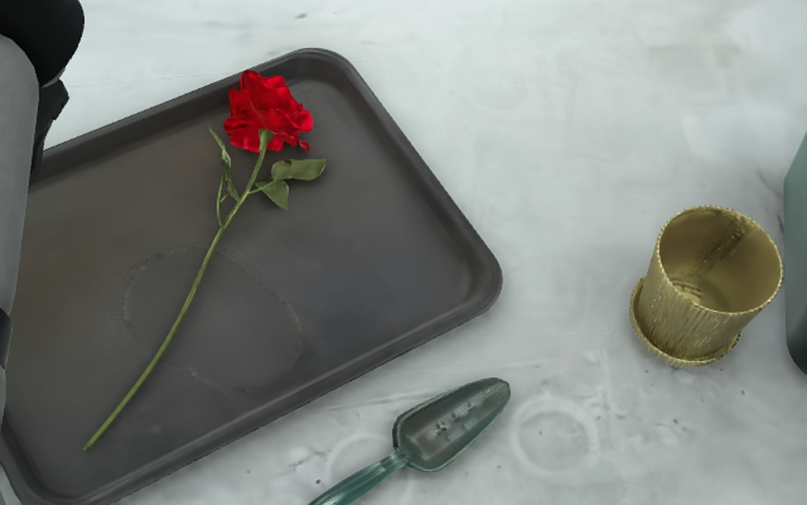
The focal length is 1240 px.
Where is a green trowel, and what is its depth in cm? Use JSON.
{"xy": [439, 419], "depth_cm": 93.5}
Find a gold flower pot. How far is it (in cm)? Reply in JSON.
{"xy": [689, 265], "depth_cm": 101.3}
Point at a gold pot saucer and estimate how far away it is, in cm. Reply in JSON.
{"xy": [689, 362], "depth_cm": 97.3}
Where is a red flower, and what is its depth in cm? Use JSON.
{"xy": [271, 123], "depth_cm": 101.7}
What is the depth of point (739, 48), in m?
1.179
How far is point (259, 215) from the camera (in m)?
1.021
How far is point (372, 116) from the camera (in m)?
1.069
